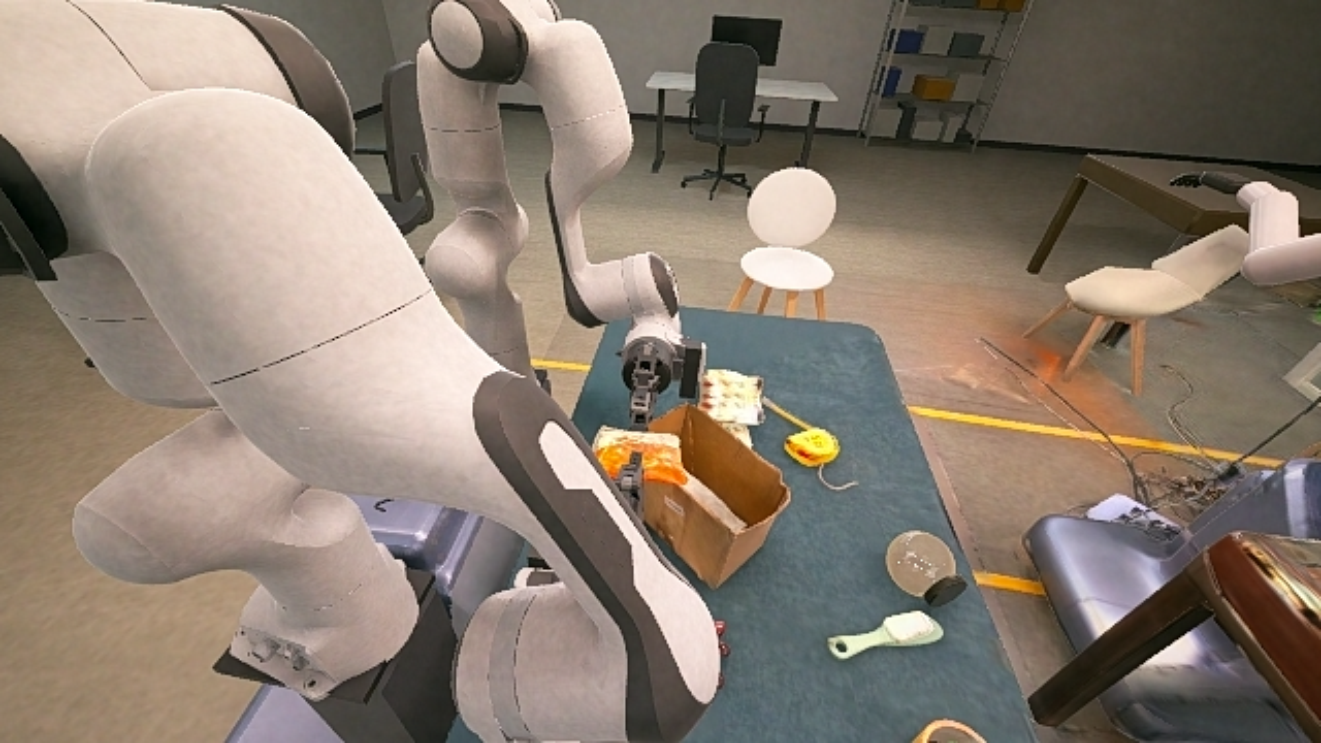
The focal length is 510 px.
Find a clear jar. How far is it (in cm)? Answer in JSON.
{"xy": [923, 560], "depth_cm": 74.0}
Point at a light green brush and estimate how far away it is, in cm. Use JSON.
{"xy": [909, 624], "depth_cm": 72.1}
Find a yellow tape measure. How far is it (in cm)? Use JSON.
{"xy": [810, 450], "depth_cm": 96.1}
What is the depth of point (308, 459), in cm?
23.6
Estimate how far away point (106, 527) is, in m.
0.383
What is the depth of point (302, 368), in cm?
21.7
